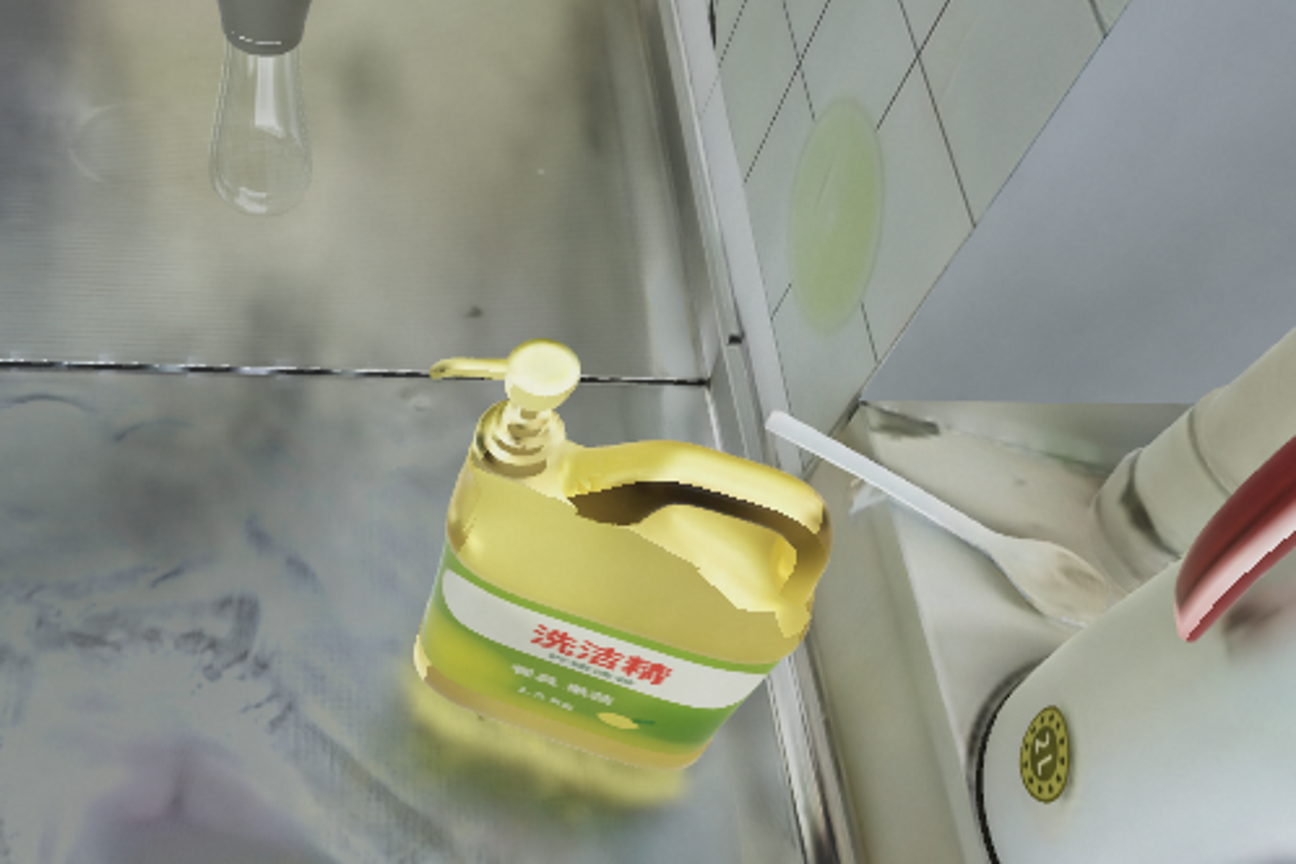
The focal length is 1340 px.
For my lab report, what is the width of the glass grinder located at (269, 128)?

0.055 m

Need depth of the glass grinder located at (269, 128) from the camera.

0.766 m

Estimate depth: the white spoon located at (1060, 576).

0.587 m

